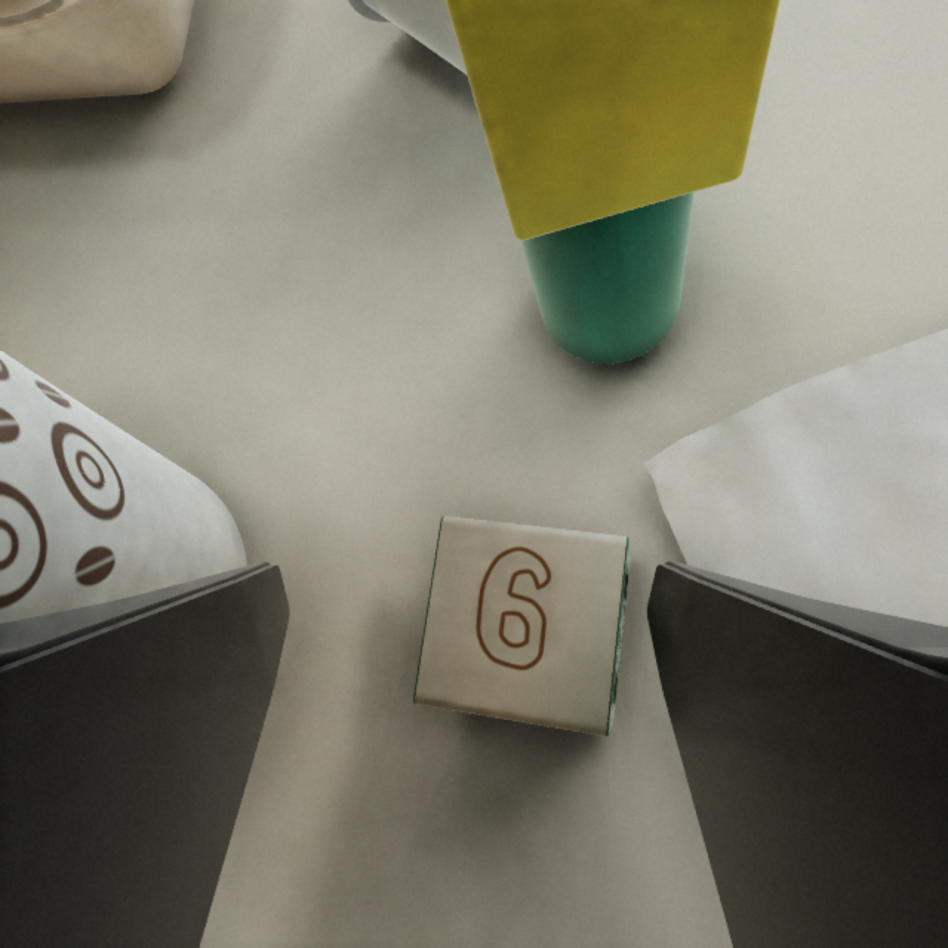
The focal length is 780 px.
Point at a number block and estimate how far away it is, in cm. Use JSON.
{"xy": [557, 646], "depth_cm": 11.9}
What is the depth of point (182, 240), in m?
0.19
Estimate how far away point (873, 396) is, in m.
0.15
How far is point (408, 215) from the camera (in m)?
0.18
